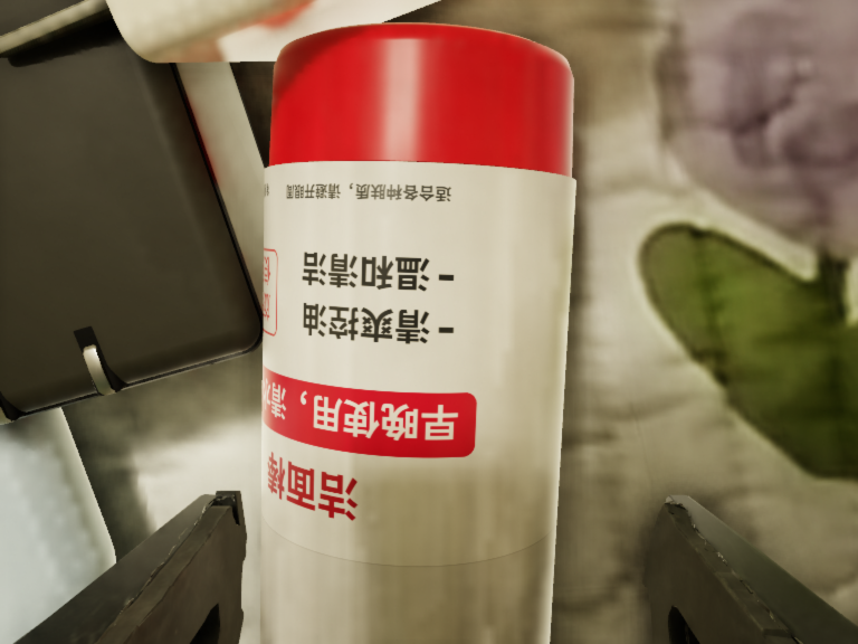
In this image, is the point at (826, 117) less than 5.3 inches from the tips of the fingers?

Yes.

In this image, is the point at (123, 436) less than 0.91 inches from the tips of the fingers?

No.

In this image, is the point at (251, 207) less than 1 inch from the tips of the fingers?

No.

